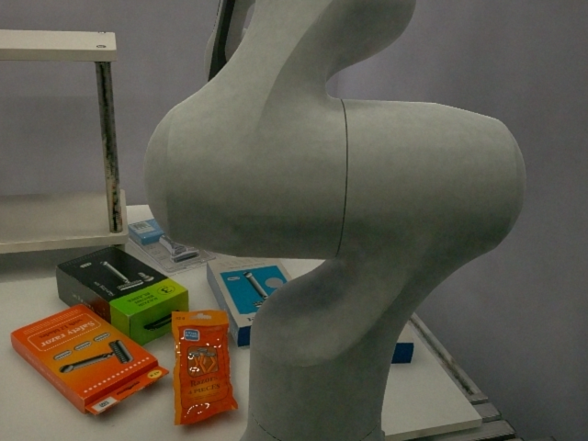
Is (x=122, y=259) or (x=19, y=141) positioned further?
(x=19, y=141)

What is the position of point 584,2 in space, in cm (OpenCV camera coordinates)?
(28.9, -21.7, 57.0)

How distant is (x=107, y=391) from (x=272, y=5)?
48.2 cm

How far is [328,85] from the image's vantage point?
1.218 meters

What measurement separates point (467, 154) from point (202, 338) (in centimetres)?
48.8

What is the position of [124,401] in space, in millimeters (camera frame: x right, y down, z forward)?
(-197, 211, 666)

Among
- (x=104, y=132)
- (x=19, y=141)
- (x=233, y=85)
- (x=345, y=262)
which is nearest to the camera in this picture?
(x=233, y=85)

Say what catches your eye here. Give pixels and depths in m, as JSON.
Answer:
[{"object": "orange razor bag", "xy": [209, 346], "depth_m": 0.731}, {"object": "white shelf", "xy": [95, 228], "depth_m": 0.929}, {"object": "orange razor box", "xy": [116, 368], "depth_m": 0.680}]

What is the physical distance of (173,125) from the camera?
0.352m

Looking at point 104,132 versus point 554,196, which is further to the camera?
point 104,132

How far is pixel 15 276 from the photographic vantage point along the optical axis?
2.974 feet

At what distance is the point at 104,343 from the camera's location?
0.724 m

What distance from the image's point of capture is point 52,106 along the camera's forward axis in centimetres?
108.1

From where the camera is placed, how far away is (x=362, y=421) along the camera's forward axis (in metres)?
0.427

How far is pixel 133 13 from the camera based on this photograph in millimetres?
1055

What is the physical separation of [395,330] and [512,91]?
0.412m

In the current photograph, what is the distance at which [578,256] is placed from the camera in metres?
0.600

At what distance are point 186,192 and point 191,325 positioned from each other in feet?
1.456
